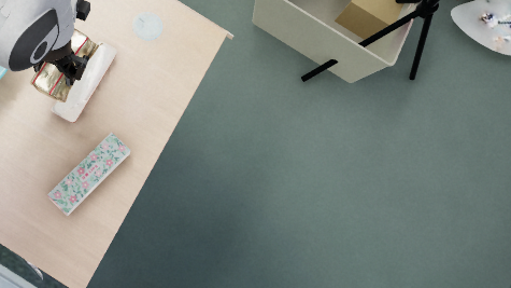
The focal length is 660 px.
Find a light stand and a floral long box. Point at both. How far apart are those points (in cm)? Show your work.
Light stand: pixel (424, 11), depth ≈ 201.1 cm
Floral long box: pixel (110, 156), depth ≈ 133.4 cm
Gap across the image ≈ 96.2 cm
Depth gap = 201.1 - 133.4 = 67.7 cm
Total distance = √(gap across the image² + depth gap²) = √(96.2² + 67.7²) = 117.6 cm
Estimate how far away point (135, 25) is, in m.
1.45
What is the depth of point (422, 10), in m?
2.02
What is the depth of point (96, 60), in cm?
140.0
